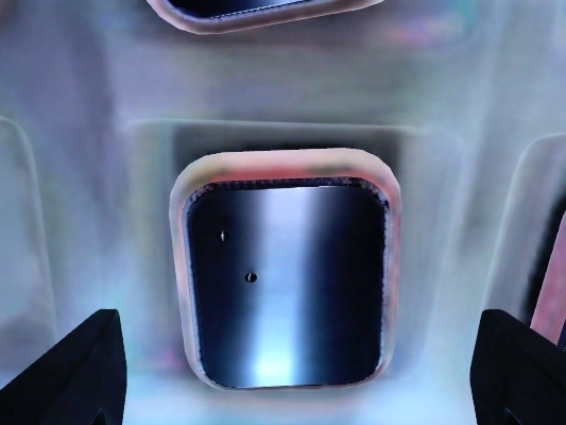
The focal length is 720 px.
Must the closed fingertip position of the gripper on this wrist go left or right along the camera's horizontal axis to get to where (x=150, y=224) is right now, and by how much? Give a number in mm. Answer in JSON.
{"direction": "left", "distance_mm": 25}

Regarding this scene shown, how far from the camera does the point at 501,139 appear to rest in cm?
11.0

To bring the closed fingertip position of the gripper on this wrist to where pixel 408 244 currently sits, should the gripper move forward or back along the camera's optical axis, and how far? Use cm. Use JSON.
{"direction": "forward", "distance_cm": 1.8}

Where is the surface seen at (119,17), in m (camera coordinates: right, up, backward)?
(-0.023, 0.027, -0.101)

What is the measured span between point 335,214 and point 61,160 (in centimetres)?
4.3

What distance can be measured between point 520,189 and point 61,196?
0.248 ft

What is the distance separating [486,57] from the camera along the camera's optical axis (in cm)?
10.3

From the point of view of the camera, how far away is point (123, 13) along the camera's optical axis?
10.1cm

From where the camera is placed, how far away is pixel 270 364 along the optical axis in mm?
122

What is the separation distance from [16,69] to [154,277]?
0.04 m

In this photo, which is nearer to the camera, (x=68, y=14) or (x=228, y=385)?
(x=68, y=14)

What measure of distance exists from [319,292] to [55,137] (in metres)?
0.05

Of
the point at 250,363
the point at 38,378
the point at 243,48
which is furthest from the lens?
the point at 250,363

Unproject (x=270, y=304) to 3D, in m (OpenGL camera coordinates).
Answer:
(-0.002, -0.015, -0.116)

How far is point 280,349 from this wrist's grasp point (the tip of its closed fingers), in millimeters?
13

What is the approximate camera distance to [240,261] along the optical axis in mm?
112

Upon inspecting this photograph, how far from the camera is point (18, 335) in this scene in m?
0.14

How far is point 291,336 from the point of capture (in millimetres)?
119

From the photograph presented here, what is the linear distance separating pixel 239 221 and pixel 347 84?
26 millimetres

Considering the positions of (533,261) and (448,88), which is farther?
(533,261)

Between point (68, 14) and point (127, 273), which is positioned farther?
point (127, 273)

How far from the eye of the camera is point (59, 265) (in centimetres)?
11.9

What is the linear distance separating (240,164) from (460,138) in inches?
1.32

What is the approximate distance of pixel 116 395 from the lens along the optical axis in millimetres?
102

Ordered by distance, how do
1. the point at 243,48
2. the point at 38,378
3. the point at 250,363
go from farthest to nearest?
the point at 250,363 → the point at 243,48 → the point at 38,378

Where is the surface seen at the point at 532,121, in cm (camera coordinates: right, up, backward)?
(3.7, 1.4, -10.9)

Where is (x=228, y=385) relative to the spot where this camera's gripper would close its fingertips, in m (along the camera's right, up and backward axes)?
(-0.012, -0.010, -0.015)
